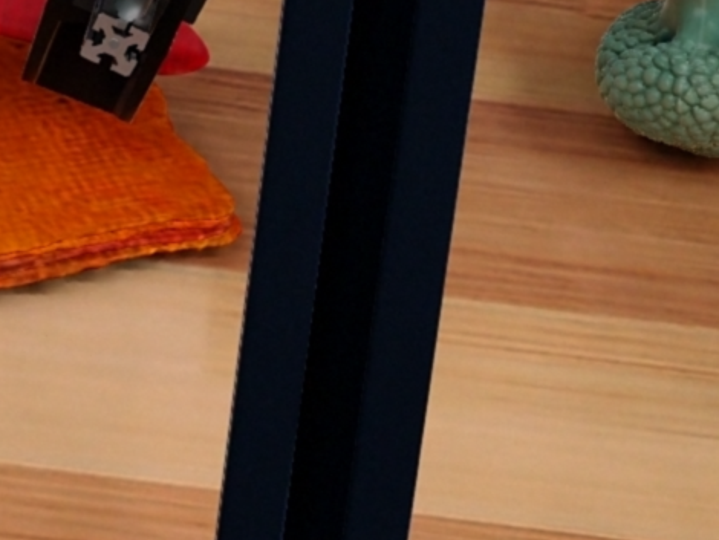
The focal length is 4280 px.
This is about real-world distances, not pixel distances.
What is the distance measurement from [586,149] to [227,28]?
3.11 inches

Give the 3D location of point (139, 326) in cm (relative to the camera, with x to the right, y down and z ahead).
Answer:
(-4.2, 1.1, 81.0)

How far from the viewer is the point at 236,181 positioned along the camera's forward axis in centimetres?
84.4

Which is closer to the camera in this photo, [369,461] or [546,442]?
[369,461]

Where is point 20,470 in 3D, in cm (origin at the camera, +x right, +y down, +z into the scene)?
(-6.2, 3.6, 77.9)

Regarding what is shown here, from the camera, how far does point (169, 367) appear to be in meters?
0.80

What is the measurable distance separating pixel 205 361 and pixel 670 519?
93 millimetres

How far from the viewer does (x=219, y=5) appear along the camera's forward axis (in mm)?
885

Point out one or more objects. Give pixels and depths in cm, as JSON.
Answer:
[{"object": "green toy", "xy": [705, 52], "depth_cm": 83.5}]

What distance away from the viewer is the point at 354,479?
45.2cm

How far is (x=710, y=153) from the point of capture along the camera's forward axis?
85.3cm

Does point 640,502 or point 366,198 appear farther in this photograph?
point 640,502

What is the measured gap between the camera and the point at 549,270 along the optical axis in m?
0.83

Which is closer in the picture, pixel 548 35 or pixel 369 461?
pixel 369 461

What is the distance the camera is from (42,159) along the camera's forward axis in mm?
827

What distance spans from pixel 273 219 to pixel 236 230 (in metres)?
0.38

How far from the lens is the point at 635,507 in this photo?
0.79m

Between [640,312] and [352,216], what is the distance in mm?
384
